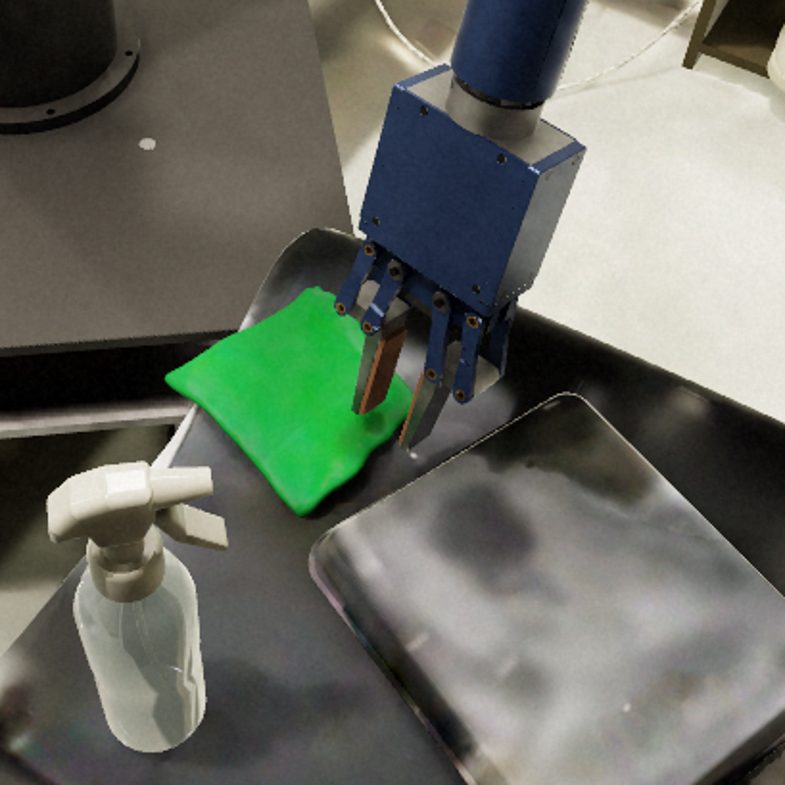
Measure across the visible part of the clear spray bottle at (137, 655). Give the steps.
True span ≈ 4.6 cm
Edges: (90, 667), (199, 640)
Span in the image = √((199 - 90)² + (667 - 640)²) = 112 px
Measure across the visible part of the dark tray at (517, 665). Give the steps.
True span ≈ 18.5 cm
Edges: (430, 735), (708, 521)
Span in the image = √((708 - 430)² + (735 - 521)²) = 351 px
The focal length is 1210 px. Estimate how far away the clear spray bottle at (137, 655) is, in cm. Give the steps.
Depth = focal length × true span / span in the image = 1210 × 4.6 / 112 = 49.7 cm
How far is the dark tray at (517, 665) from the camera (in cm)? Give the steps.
Depth = focal length × true span / span in the image = 1210 × 18.5 / 351 = 63.8 cm
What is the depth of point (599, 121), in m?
1.561
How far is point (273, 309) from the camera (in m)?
0.737
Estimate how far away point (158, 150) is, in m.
0.928
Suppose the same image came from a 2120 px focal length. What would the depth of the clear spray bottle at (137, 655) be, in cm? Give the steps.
Depth = focal length × true span / span in the image = 2120 × 4.6 / 112 = 87.1 cm
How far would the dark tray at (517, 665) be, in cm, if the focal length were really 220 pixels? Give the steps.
Depth = focal length × true span / span in the image = 220 × 18.5 / 351 = 11.6 cm
